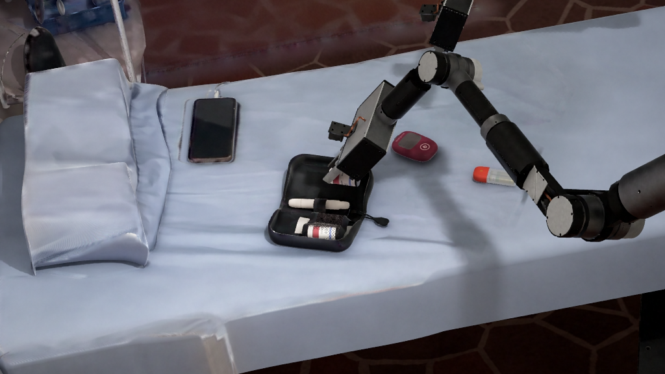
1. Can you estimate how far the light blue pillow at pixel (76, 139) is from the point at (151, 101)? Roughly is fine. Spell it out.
twenty-two centimetres
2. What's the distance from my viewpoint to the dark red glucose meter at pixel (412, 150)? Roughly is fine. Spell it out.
two hundred forty-six centimetres
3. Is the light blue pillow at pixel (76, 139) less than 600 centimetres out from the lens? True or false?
true
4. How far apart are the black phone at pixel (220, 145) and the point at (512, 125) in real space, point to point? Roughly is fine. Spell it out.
sixty-nine centimetres
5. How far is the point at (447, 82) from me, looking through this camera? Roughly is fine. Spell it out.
two hundred fourteen centimetres
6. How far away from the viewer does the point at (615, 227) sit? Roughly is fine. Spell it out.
one hundred ninety-four centimetres
